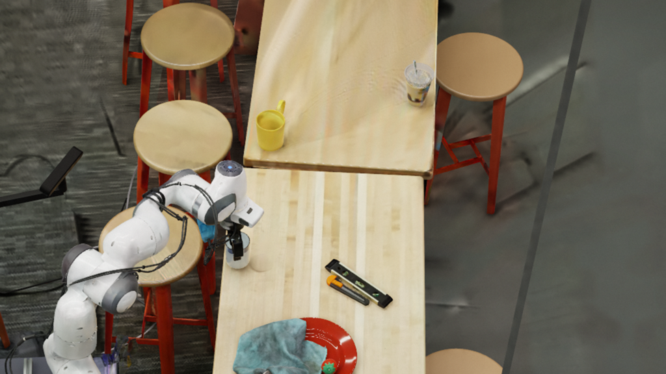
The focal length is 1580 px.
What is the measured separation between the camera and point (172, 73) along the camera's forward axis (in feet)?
20.215

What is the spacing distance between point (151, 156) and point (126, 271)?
1397mm

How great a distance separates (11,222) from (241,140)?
3.100ft

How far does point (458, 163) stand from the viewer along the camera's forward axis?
235.95 inches

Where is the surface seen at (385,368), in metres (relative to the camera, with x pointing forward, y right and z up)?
(4.414, 0.146, -0.508)

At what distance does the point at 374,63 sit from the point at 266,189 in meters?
0.659

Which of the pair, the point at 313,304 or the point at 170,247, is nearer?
the point at 313,304

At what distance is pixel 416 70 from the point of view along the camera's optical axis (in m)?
4.991

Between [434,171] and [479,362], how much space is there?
4.170 ft

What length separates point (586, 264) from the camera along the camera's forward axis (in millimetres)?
5929

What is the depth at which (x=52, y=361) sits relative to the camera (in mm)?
4159

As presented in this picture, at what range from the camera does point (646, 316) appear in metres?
5.784

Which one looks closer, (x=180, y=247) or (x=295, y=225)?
(x=180, y=247)

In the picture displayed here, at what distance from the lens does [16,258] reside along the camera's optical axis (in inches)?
229.90

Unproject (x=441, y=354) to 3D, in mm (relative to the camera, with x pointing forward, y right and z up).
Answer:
(4839, 331, -515)

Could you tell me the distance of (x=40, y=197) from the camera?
4513 millimetres

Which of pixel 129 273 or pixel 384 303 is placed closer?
pixel 129 273
